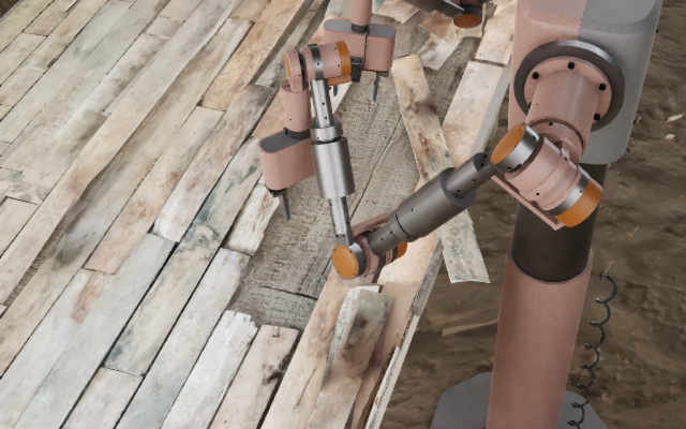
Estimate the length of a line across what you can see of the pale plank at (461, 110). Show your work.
Physical span ≈ 8.3 cm
Endpoints: (450, 106), (483, 119)
Span in the image = √((483 - 450)² + (119 - 106)²) = 35 px
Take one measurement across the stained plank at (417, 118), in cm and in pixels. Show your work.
Physical span ≈ 7.3 cm
Endpoints: (405, 122), (436, 113)
Span in the image = √((436 - 405)² + (122 - 113)²) = 32 px
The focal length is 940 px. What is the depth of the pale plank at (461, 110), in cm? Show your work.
Distance = focal length × physical span / span in the image = 940 × 8.3 / 35 = 222.9 cm
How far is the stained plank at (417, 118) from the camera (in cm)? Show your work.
Distance = focal length × physical span / span in the image = 940 × 7.3 / 32 = 214.4 cm
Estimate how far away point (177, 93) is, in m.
2.251
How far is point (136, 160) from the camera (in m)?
2.091
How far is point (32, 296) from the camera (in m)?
1.829
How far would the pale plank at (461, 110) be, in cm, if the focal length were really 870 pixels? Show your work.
Distance = focal length × physical span / span in the image = 870 × 8.3 / 35 = 206.3 cm
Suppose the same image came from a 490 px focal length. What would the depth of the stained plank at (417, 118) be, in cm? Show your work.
Distance = focal length × physical span / span in the image = 490 × 7.3 / 32 = 111.8 cm
